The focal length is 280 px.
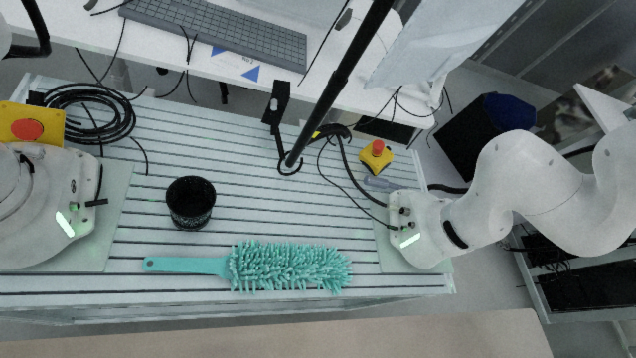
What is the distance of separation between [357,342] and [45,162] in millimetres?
574

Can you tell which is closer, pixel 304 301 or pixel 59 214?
pixel 59 214

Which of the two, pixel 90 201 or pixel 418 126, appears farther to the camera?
pixel 418 126

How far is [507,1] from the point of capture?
763mm

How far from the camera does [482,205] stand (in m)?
0.520

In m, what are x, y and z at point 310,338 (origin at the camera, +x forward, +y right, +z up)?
(0.443, -0.012, -0.255)

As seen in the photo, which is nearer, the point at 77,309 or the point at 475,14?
the point at 475,14

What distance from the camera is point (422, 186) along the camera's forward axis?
919mm

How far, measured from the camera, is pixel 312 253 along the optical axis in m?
0.609

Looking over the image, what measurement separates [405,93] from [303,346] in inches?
31.38

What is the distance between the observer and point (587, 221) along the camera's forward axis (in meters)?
0.423

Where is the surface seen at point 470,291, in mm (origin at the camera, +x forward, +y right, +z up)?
(1689, 928, -686)

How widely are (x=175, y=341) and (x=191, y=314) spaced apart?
70.9cm

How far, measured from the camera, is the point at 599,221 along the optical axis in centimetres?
41.1

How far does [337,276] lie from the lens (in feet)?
1.999

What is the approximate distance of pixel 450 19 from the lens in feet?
2.086

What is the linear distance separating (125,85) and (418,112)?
1.069 m
